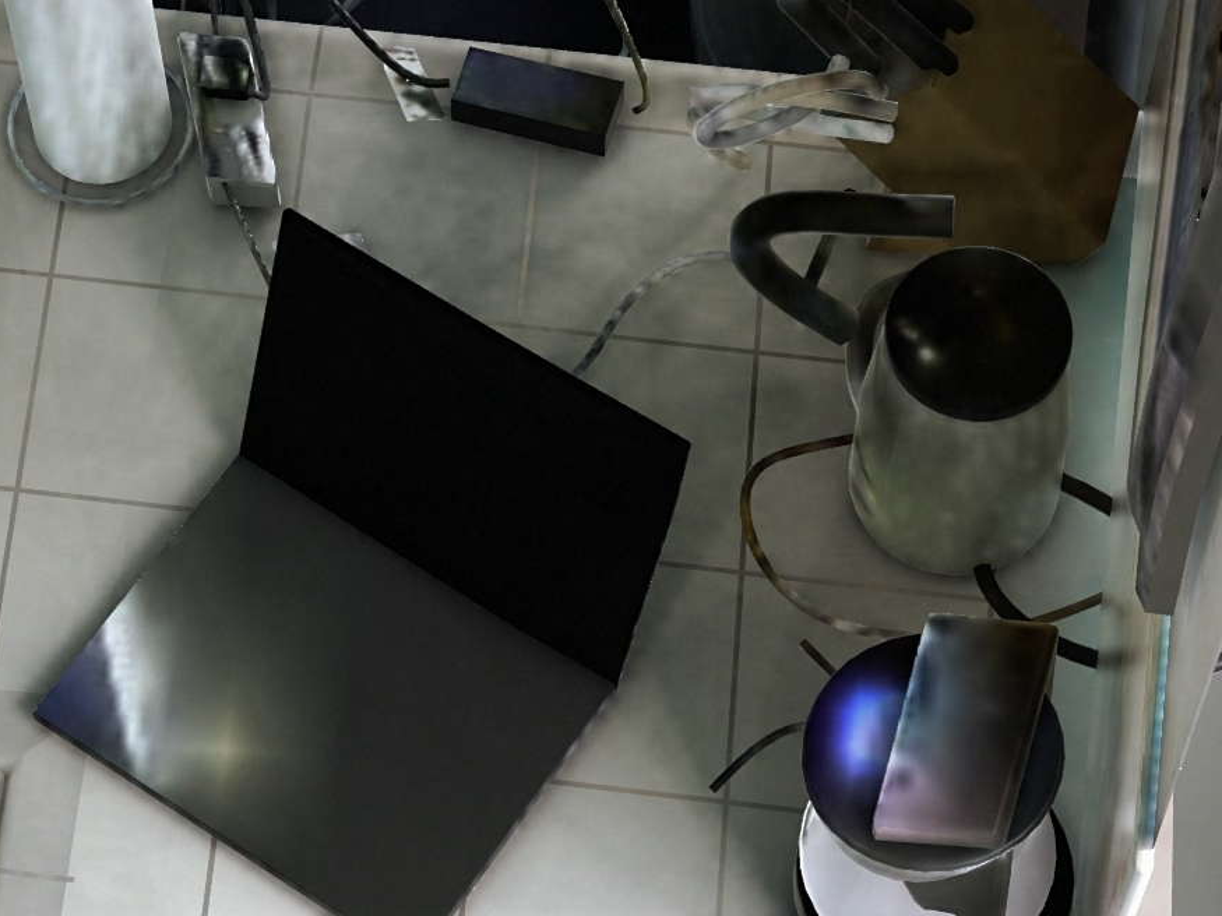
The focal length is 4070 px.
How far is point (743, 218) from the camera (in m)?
2.418
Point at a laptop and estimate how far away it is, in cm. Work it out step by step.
Pixel: (430, 524)
Edges: (221, 841), (513, 341)
Span in pixels = √((513 − 221)² + (841 − 341)²) = 579 px
True span ≈ 35.5 cm
Depth = focal length × true span ÷ span in pixels = 4070 × 35.5 ÷ 579 = 249.5 cm
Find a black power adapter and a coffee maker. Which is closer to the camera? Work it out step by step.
Black power adapter: at (542, 98), depth ≈ 265.6 cm
Coffee maker: at (886, 830), depth ≈ 217.7 cm
Compare the depths: 217.7 < 265.6
Answer: coffee maker
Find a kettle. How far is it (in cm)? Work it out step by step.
Pixel: (975, 341)
Edges: (860, 393), (1069, 426)
Span in pixels = √((1069 − 860)² + (426 − 393)²) = 212 px
True span ≈ 12.6 cm
Depth = focal length × true span ÷ span in pixels = 4070 × 12.6 ÷ 212 = 241.9 cm
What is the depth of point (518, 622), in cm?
249.5
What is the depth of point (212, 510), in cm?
254.2
